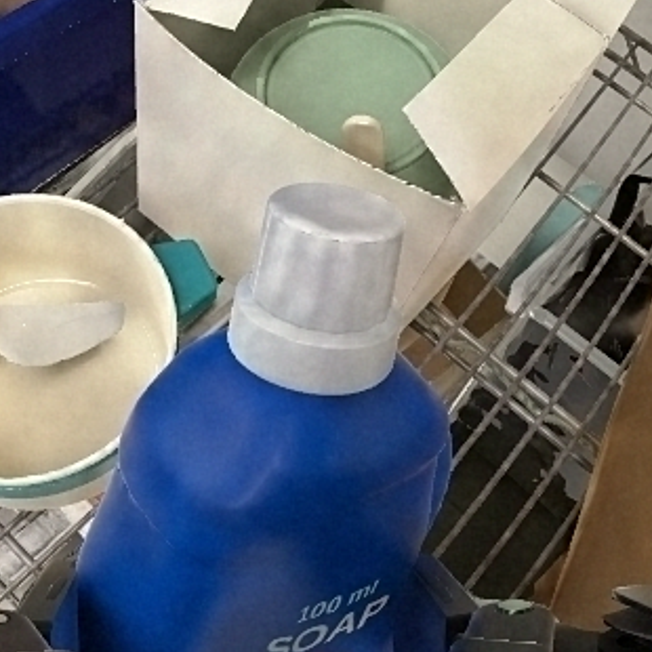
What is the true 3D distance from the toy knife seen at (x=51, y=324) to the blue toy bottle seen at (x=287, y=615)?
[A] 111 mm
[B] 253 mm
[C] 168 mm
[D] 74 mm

B

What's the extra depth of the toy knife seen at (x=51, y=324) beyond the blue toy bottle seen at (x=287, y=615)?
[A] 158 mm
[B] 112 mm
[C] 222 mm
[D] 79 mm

C

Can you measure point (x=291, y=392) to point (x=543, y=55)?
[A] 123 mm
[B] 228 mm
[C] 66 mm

B

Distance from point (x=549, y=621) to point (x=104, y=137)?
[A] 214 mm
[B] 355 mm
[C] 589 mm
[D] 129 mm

B

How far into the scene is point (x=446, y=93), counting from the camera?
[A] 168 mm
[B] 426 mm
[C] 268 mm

C

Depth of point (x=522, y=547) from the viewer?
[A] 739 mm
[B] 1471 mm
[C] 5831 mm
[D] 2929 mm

A

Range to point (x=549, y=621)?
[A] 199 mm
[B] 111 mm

B

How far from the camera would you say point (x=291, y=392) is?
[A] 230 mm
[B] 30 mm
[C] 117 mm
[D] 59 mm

C

